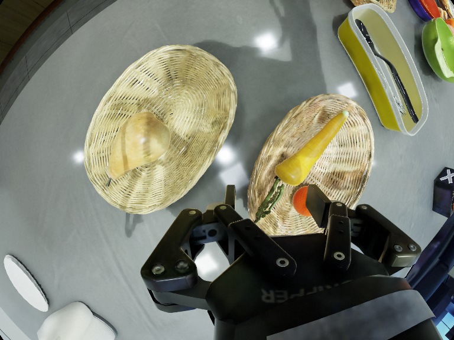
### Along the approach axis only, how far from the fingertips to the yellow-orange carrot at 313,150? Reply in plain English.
Approx. 8.6 cm.

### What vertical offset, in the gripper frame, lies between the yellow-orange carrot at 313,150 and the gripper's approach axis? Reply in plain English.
You need 2.0 cm up.

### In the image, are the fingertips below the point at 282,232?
No.

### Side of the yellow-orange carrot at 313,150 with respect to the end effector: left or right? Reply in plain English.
I'm going with right.

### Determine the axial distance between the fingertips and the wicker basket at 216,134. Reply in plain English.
Looks like 7.8 cm.

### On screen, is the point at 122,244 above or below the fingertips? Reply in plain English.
The point at 122,244 appears below the fingertips in the image.

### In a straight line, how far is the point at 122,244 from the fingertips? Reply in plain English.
28.7 cm from the fingertips.

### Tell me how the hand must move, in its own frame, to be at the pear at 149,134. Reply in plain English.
It's 12.7 cm left, 4.4 cm up and 4.5 cm forward in the gripper's frame.

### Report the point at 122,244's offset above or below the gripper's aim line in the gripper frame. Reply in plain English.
The up/down move of the end effector in its own frame that lines it up with the point at 122,244 is 15.2 cm down.

